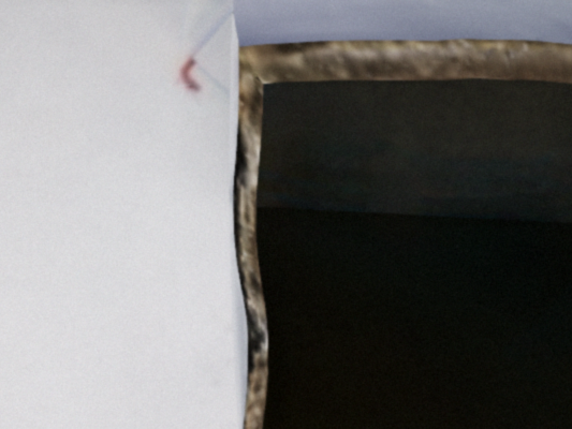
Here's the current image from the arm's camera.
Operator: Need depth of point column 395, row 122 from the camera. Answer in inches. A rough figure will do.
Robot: 11 inches
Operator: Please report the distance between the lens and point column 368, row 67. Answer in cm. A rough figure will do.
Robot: 10 centimeters
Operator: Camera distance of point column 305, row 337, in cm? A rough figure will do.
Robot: 21 centimeters
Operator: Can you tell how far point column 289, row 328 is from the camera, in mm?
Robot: 210 millimeters
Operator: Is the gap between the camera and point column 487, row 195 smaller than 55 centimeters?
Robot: yep
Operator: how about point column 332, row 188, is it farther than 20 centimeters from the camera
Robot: yep
